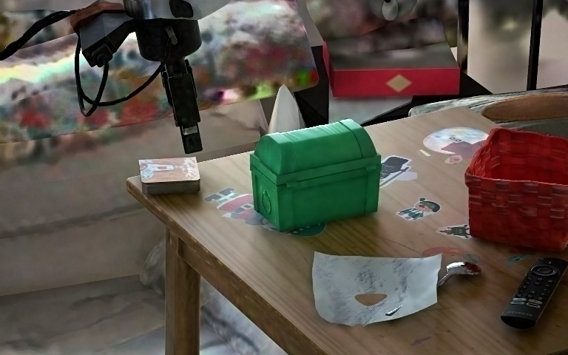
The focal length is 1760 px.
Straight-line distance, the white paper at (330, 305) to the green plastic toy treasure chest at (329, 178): 0.2 metres.
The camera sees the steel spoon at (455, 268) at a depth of 1.9 metres.
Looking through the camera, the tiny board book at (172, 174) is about 2.1 metres away.
